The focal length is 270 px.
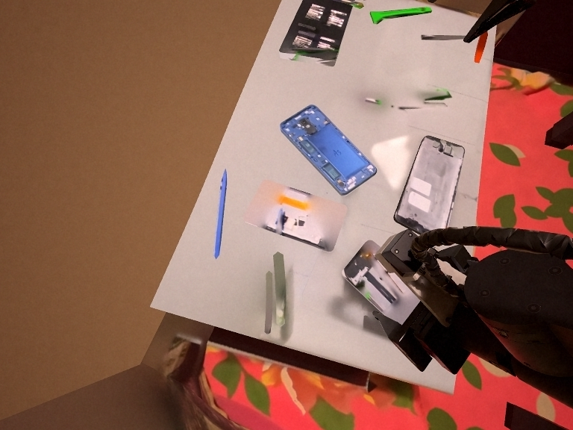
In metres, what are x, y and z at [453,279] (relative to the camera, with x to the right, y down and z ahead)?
(0.162, 0.063, 0.263)

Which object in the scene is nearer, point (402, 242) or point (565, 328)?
point (565, 328)

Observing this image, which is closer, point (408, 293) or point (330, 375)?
point (408, 293)

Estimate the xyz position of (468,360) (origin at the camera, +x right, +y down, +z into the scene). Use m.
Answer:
(0.351, 0.282, 0.524)

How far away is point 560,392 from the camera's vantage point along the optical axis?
183 mm

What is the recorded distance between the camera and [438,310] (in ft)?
0.83

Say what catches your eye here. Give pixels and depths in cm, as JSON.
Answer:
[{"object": "blue plastic stick", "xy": [221, 208], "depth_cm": 44.2}, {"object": "green plastic scraper", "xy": [381, 16], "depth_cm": 54.9}, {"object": "grey-green strip", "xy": [278, 279], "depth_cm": 39.3}, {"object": "black screwdriver bit case", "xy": [318, 19], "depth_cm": 53.8}]

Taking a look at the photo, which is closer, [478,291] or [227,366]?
[478,291]

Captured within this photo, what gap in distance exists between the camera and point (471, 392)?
0.51 meters

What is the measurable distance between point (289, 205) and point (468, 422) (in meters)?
0.51

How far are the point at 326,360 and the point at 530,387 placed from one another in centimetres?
37.7

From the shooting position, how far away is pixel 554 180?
632mm

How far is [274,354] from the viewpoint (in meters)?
0.55

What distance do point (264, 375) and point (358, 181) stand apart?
1.369ft

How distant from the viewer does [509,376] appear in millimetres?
512

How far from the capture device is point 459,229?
142mm

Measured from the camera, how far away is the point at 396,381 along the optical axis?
0.52 m
